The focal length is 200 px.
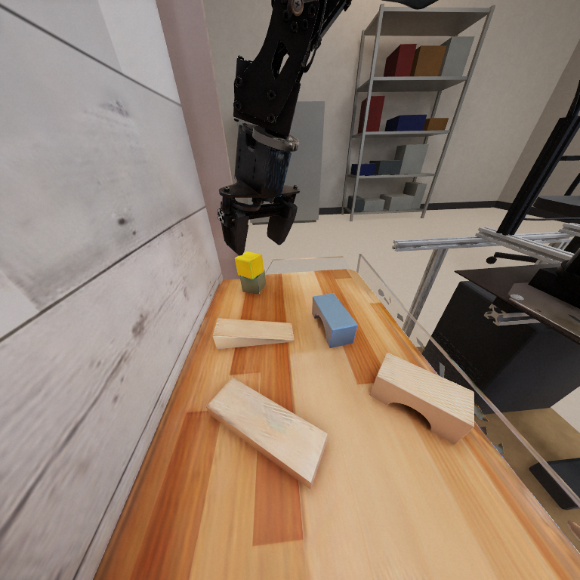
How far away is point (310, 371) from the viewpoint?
19.4 centimetres

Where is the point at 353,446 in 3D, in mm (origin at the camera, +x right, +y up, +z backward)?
(46, -113, -142)

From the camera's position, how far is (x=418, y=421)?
0.155 metres

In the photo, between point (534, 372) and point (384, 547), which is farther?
point (534, 372)

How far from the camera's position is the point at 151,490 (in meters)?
0.126

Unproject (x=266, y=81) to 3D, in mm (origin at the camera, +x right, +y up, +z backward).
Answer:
(-16, 141, -132)

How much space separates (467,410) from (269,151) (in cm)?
24.2

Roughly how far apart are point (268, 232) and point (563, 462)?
0.708 meters

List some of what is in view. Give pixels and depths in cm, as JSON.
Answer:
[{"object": "wooden arch", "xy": [389, 384], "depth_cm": 15.2}, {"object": "plain wood block", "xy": [232, 408], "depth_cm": 15.2}, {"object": "yellow block", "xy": [248, 264], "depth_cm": 27.4}, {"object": "green cube", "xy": [248, 284], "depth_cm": 30.1}, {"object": "blue arch", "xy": [337, 319], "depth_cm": 21.2}]

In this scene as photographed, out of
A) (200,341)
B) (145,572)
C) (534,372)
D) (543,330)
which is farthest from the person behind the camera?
(534,372)

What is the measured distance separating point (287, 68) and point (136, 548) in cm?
29.7

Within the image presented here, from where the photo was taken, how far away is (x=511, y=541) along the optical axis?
0.106m

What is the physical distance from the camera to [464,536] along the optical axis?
0.353 feet

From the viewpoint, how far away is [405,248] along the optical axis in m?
0.442

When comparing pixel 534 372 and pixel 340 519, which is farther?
pixel 534 372

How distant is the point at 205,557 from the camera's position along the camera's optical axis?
0.341ft

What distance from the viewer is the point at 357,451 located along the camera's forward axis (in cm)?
14.0

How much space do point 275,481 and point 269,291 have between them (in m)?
0.223
